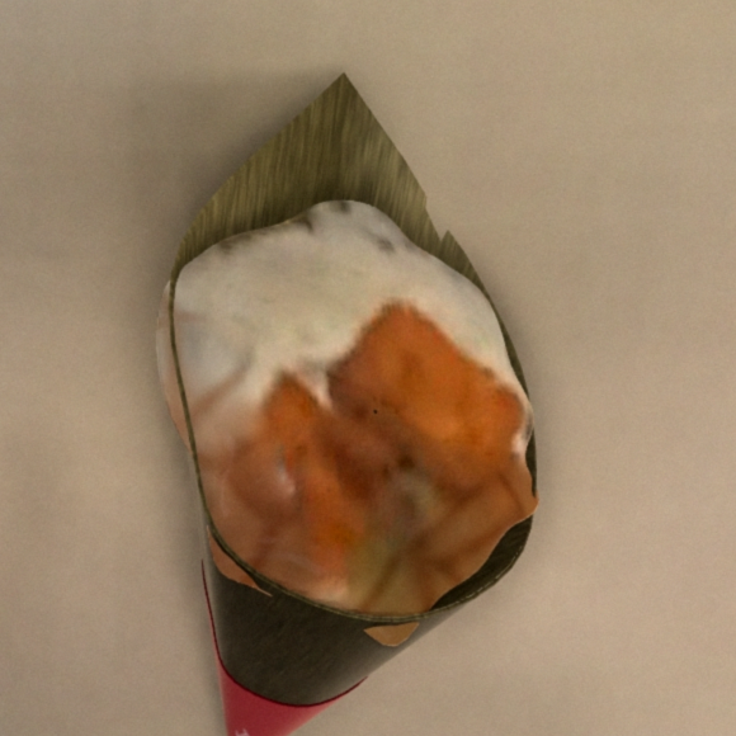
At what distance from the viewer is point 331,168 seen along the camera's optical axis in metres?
0.16

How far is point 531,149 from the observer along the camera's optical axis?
16.4 centimetres

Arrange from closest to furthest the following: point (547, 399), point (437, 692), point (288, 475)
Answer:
point (288, 475) → point (547, 399) → point (437, 692)

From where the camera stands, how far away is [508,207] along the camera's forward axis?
0.551ft

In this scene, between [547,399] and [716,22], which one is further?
[547,399]

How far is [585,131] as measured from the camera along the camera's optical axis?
0.536ft

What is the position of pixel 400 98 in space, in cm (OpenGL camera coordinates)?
(0.5, 4.5, -16.2)

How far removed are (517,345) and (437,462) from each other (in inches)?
1.42

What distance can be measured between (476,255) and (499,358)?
20mm

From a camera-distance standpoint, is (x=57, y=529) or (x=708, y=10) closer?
(x=708, y=10)

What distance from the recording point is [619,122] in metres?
0.16

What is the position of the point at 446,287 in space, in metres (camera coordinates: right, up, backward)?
(0.013, 0.014, -0.162)

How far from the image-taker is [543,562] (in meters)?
0.19

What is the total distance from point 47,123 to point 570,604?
5.33 inches

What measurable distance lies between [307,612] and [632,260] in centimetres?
8.4

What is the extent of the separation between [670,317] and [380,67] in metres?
0.07

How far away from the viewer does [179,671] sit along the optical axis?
0.667 feet

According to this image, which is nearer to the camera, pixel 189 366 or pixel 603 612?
pixel 189 366

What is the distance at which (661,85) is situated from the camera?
0.527 feet

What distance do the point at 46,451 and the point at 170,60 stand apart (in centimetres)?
7.8

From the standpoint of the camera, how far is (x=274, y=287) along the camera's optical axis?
14.8 cm

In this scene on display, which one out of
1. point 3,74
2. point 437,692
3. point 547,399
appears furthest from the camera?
point 437,692

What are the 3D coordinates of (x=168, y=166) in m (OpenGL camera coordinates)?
(-0.035, 0.035, -0.166)
